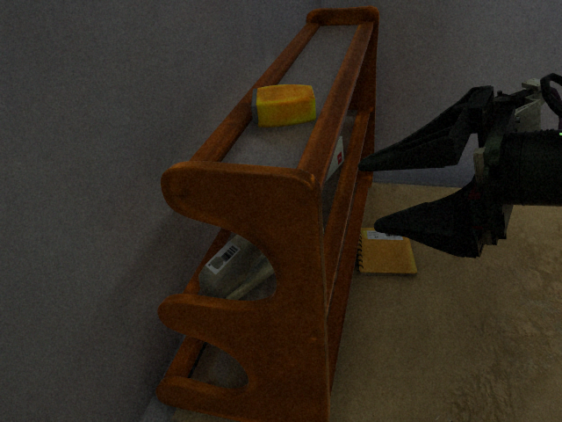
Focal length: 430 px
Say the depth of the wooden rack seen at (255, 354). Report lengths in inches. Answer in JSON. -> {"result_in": 14.9}
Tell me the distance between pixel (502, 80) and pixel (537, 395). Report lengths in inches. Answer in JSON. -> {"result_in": 19.1}
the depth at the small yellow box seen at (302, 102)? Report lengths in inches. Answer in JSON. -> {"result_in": 14.2}
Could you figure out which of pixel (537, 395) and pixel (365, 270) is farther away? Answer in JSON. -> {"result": "pixel (365, 270)"}
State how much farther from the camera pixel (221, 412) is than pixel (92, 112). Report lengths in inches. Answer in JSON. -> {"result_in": 3.8}
